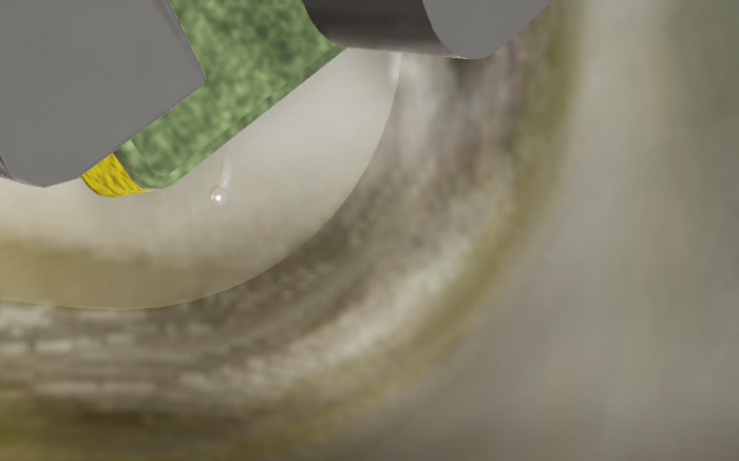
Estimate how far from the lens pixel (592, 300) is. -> about 179 millimetres
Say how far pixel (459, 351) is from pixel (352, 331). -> about 21 millimetres
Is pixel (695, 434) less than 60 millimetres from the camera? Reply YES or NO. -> NO
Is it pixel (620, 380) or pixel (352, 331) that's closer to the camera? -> pixel (620, 380)
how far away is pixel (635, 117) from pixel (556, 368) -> about 55 millimetres
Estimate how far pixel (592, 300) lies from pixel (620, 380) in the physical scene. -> about 26 millimetres
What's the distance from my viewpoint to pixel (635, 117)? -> about 197 millimetres
